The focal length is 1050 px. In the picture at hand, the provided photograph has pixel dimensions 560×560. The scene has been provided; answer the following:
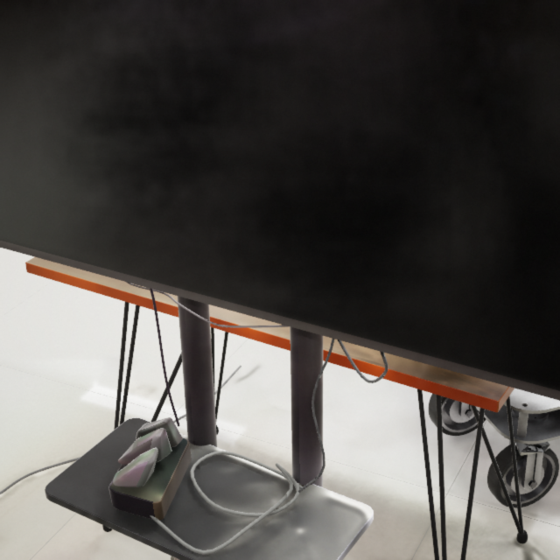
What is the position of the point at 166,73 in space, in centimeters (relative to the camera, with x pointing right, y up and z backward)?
(-14.1, 25.7, -131.3)

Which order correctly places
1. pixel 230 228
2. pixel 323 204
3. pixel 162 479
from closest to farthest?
pixel 323 204 → pixel 230 228 → pixel 162 479

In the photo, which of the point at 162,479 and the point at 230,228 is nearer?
the point at 230,228

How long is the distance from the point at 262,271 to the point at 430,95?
0.359 metres

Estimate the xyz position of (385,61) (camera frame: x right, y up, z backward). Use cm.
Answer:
(11.5, 23.8, -114.8)

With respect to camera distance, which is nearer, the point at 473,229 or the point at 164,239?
the point at 473,229

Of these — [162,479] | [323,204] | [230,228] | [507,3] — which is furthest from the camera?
[162,479]

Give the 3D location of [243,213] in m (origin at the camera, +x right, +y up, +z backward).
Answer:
(-0.047, 0.086, -1.351)

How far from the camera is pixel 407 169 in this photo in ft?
3.922

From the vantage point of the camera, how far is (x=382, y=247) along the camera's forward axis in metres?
1.263

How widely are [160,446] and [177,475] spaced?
0.070 metres

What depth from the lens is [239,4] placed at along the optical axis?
121.1cm

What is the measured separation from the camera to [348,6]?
1140 millimetres

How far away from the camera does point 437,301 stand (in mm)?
1257

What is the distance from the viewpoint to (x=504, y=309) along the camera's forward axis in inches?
47.79

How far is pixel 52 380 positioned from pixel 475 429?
1237 millimetres

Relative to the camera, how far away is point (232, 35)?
123.6 centimetres

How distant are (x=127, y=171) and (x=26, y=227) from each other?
0.809 ft

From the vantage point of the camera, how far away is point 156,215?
1.434m

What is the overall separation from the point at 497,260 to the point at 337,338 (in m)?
0.266

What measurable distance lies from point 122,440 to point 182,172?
0.629 metres

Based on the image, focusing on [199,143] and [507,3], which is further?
[199,143]

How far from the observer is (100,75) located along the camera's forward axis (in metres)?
1.371
